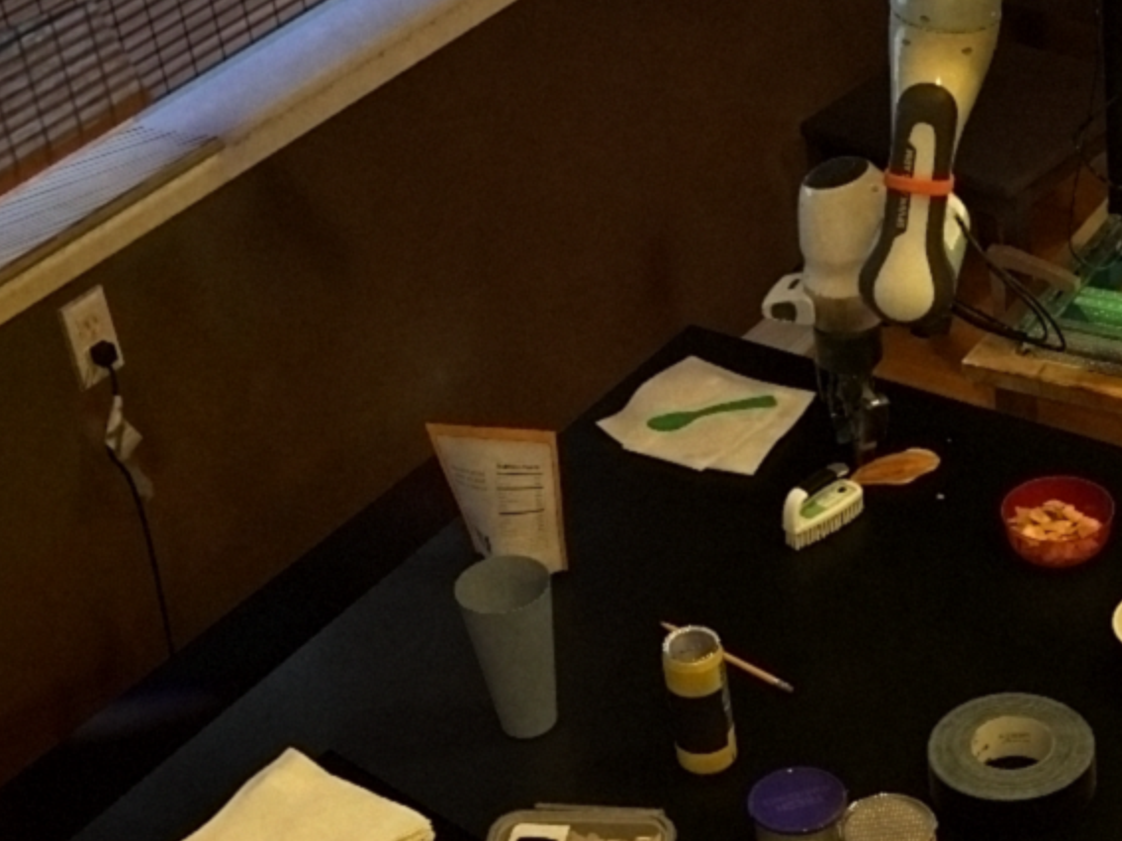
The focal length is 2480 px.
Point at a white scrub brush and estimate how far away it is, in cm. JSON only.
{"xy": [812, 521], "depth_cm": 266.3}
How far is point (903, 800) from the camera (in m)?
2.254
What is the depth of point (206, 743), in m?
2.518
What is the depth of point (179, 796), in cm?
245.7
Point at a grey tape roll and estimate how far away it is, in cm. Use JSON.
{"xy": [1071, 790], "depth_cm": 227.0}
